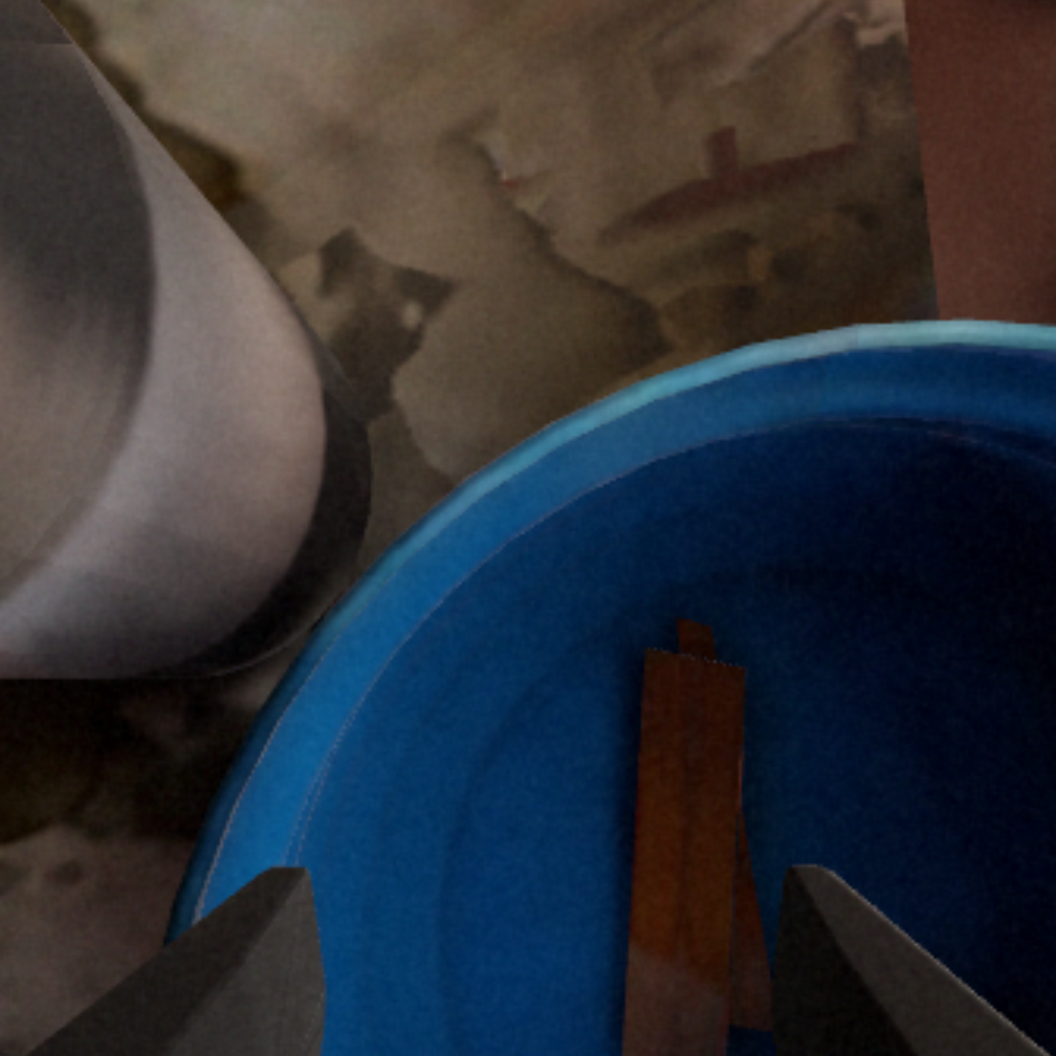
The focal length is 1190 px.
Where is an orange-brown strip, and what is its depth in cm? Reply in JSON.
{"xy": [680, 1001], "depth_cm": 25.4}
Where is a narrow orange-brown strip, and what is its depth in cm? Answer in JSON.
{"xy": [746, 1010], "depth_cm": 25.6}
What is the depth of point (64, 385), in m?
0.133
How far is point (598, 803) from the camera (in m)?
0.266
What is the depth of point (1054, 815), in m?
0.259
